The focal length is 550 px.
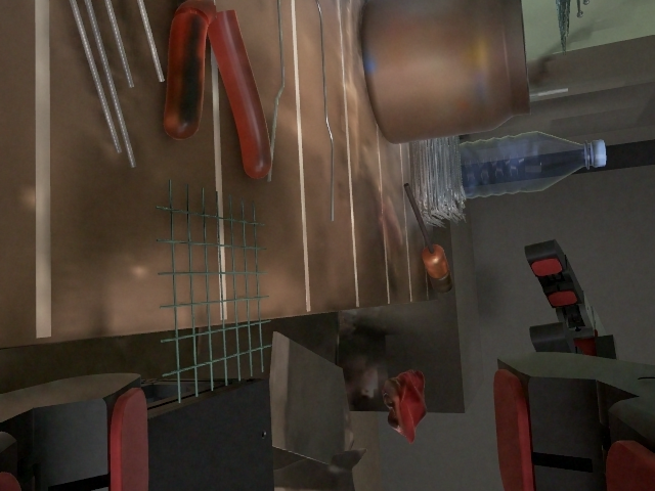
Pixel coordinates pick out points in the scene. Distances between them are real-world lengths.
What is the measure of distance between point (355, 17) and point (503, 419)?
408 mm

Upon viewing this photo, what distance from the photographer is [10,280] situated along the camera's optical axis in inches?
5.60

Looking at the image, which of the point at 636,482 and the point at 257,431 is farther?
the point at 257,431

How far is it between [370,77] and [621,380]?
0.404 m

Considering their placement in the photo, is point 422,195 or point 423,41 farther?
point 422,195

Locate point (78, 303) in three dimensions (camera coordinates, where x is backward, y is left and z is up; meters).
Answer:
(-0.162, 0.073, -0.017)

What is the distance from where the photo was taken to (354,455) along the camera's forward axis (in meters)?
1.101

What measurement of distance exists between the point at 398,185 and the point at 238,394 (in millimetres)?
278

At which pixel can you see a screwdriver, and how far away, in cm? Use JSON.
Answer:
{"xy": [437, 254], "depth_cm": 65.2}

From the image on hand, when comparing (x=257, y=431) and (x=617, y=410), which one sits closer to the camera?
(x=617, y=410)

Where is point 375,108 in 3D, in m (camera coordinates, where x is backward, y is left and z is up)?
(-0.491, -0.042, 0.121)

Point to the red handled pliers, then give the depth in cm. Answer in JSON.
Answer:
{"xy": [253, 135], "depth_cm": 25.8}

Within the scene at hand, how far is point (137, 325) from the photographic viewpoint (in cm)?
18.5

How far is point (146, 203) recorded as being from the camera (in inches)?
7.70

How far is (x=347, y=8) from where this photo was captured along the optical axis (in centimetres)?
45.5

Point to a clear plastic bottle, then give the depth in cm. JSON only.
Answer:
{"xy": [549, 166], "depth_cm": 59.7}

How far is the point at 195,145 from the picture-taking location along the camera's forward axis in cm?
22.8

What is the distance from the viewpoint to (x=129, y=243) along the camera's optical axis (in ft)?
0.608

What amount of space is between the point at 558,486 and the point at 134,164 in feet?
0.507

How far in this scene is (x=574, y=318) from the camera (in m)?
0.801
